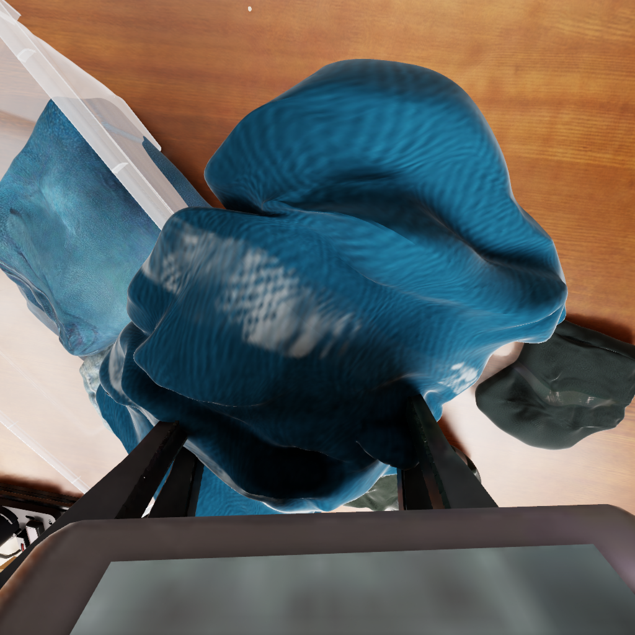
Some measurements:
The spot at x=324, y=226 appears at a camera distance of 2.8 in.
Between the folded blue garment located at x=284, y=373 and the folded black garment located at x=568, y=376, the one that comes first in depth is the folded blue garment.
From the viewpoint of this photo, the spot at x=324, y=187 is 2.7 in away.
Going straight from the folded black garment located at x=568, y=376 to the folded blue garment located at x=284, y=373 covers 14.8 in.
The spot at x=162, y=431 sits 3.6 in from the camera.
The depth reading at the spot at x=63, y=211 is 11.1 in.
